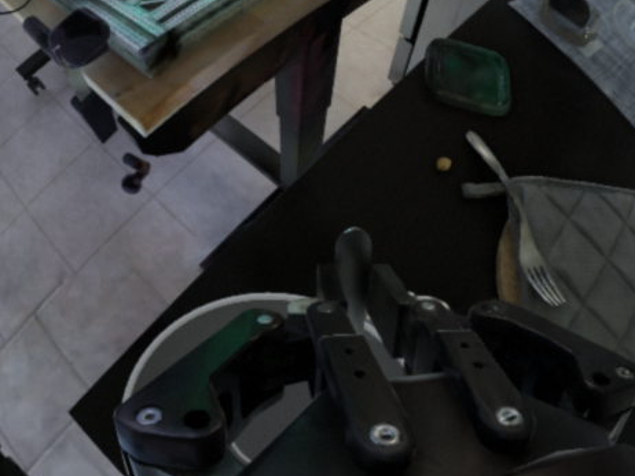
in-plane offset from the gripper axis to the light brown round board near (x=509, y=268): right by 15.5 centimetres, down by 4.6 centimetres
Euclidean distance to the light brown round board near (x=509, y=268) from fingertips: 20.3 centimetres
